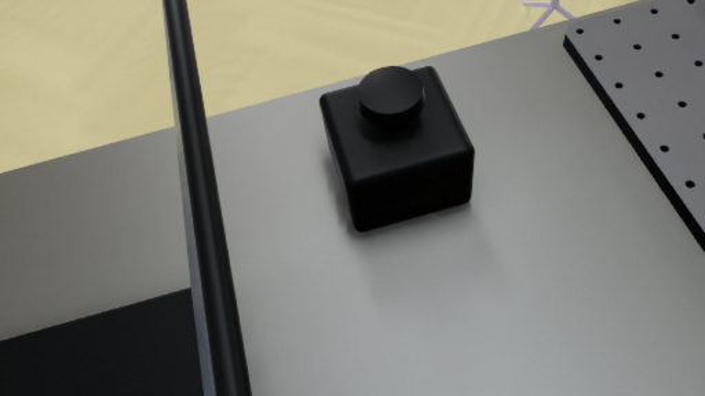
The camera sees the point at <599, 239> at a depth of 0.396 m.
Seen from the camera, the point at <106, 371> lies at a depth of 0.363 m.
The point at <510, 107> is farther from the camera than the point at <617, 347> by 0.107 m.
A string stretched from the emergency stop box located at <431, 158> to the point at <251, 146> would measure 0.155 m.
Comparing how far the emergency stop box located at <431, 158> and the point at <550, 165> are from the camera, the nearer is the emergency stop box located at <431, 158>.
